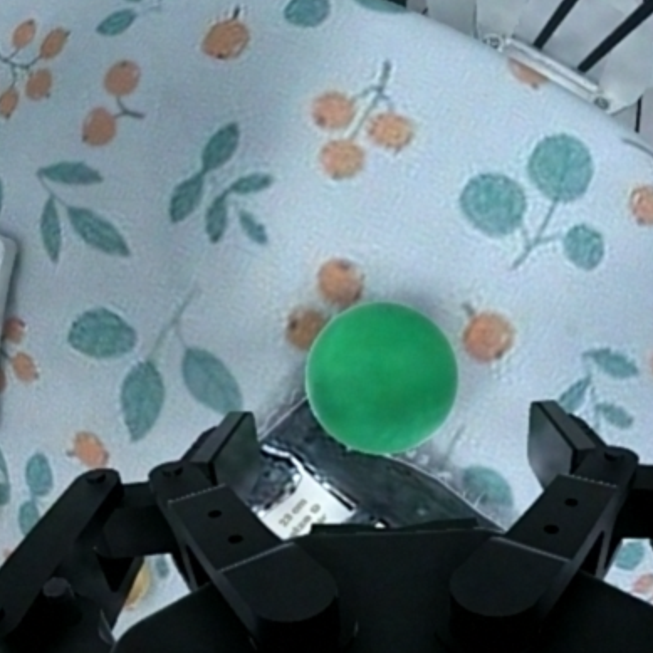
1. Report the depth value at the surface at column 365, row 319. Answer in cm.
17.4 cm
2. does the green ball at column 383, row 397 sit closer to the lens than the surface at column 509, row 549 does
nope
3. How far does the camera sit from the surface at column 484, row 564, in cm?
5.6 cm
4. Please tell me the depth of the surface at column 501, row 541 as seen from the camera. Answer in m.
0.061 m
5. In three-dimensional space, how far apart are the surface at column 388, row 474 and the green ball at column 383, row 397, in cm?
6.5 cm
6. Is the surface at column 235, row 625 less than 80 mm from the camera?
yep
